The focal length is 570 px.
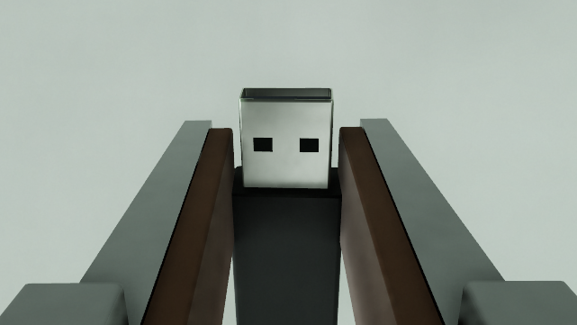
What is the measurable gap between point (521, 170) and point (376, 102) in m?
0.047

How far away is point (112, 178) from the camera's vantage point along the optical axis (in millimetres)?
162

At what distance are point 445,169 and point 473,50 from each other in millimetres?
35

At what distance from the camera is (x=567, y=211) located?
0.552 ft

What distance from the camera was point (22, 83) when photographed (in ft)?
0.480

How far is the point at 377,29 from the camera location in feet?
0.454

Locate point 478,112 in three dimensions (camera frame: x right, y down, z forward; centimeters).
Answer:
(4.9, -1.3, 15.0)

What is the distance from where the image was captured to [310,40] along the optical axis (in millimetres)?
140

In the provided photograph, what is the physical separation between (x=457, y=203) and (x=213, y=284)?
0.411 ft

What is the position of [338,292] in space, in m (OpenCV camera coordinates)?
(0.007, 0.019, 0.083)

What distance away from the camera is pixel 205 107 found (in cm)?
15.0

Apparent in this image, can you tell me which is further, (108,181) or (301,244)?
(108,181)

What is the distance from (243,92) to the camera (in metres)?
0.075

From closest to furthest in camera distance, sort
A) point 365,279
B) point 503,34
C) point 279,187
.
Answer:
point 365,279
point 279,187
point 503,34

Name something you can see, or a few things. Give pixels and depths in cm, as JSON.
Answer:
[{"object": "usb plug", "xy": [280, 221], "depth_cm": 7.7}]

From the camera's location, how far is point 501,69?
0.144 meters

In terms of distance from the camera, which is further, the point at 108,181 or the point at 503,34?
the point at 108,181

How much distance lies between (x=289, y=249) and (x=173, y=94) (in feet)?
0.265
